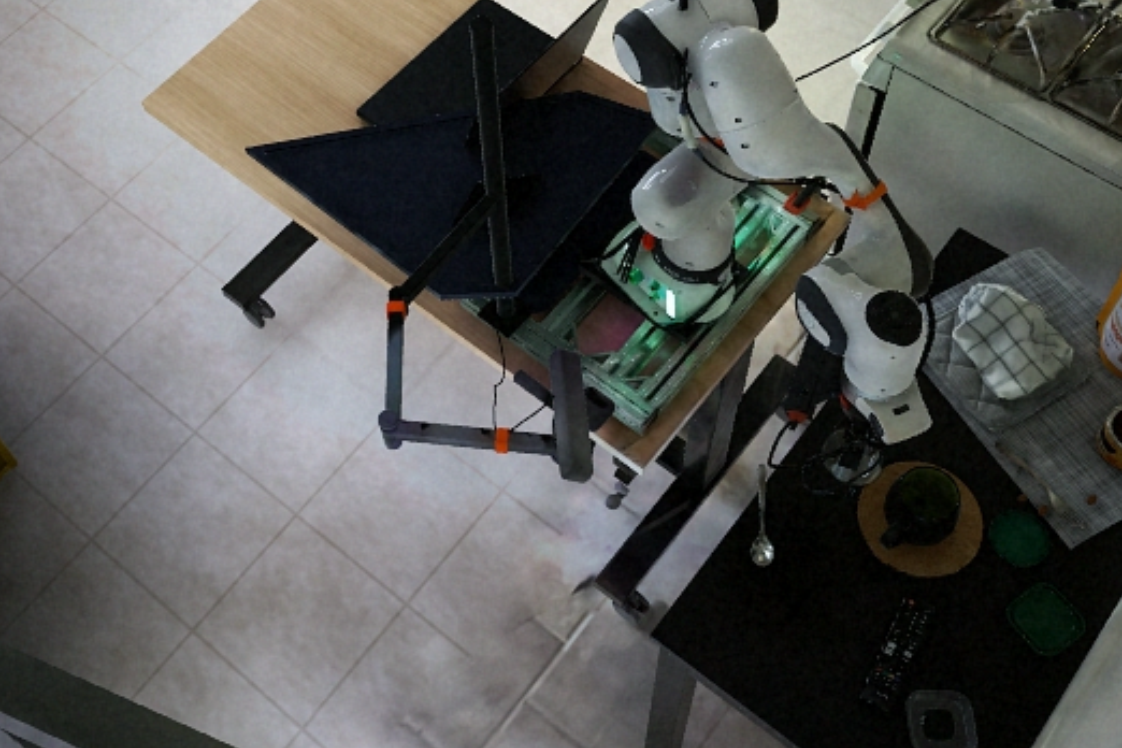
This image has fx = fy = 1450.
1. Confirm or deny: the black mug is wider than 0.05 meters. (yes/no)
Yes
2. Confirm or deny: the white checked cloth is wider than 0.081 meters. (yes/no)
Yes
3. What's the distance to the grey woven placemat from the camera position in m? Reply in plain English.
The grey woven placemat is at a depth of 2.27 meters.
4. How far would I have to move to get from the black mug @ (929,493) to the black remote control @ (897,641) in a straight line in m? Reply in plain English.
Taking depth into account, the black mug @ (929,493) and the black remote control @ (897,641) are 0.23 meters apart.
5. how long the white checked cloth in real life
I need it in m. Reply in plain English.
Based on the photo, the length of the white checked cloth is estimated at 0.19 meters.
